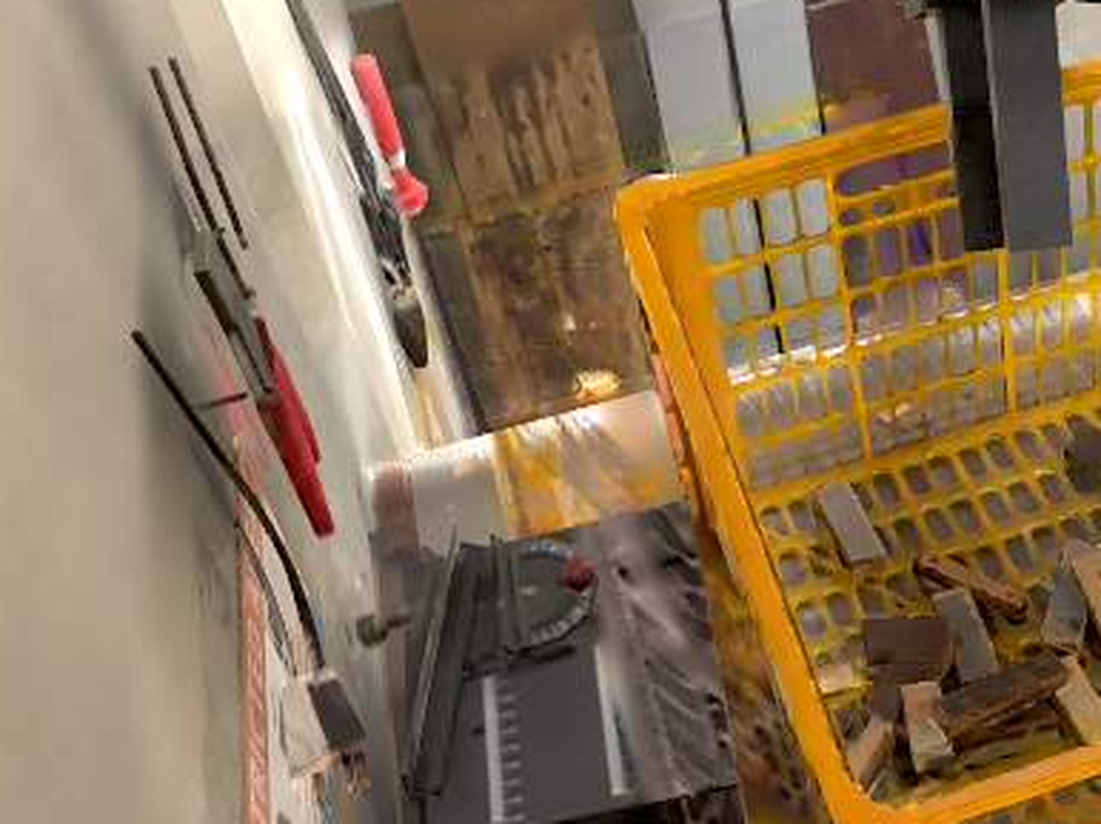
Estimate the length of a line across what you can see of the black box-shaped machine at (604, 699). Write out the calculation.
True size ≈ 14.8 cm
Opposite edges: (408, 737), (721, 678)
Apparent size = √((721 − 408)² + (737 − 678)²) = 319 px
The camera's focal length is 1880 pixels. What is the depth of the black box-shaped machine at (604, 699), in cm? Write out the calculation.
Depth = focal length × true size ÷ apparent size = 1880 × 14.8 ÷ 319 = 87.2 cm
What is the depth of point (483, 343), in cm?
193.2
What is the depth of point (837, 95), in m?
1.925
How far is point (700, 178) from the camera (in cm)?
94.1
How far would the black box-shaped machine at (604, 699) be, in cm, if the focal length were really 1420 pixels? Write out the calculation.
Depth = focal length × true size ÷ apparent size = 1420 × 14.8 ÷ 319 = 65.9 cm
